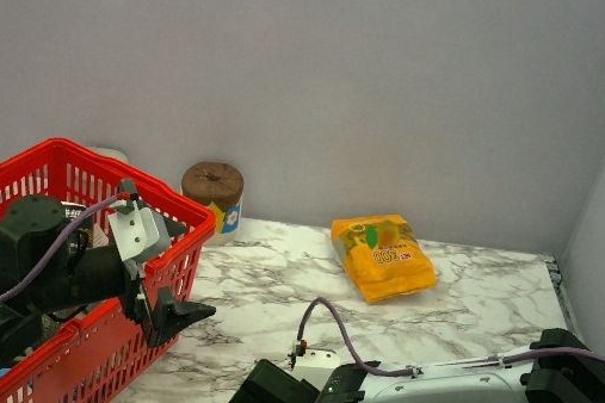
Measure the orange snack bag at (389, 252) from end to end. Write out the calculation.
Actual size ≈ 13.9 cm
Edges: (341, 263), (419, 246)
Apparent size = √((419 - 341)² + (263 - 246)²) = 80 px
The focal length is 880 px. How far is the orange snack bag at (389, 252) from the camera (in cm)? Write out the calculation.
Depth = focal length × actual size / apparent size = 880 × 13.9 / 80 = 152.9 cm
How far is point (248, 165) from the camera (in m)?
1.604
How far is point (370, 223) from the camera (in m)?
1.579
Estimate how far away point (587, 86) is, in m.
1.500
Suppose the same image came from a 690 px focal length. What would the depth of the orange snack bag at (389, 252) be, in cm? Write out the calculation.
Depth = focal length × actual size / apparent size = 690 × 13.9 / 80 = 119.9 cm
